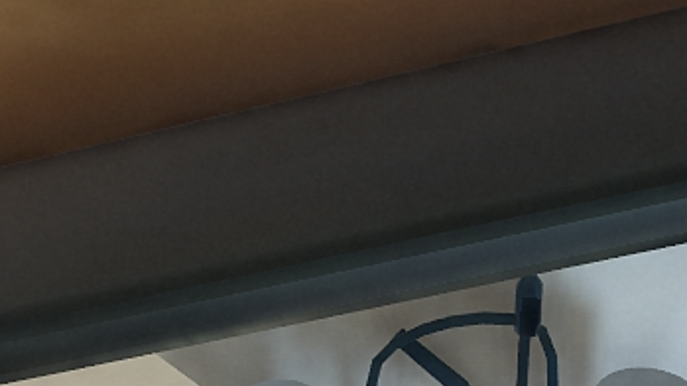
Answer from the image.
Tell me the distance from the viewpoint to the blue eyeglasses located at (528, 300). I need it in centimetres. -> 14.2 cm
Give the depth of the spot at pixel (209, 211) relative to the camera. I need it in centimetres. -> 9.6 cm
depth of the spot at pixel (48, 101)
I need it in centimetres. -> 15.7 cm
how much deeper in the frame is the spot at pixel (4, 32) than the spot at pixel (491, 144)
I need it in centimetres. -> 6.4 cm
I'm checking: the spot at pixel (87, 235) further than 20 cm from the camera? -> Nope
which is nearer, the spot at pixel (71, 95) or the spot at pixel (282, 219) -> The spot at pixel (282, 219)
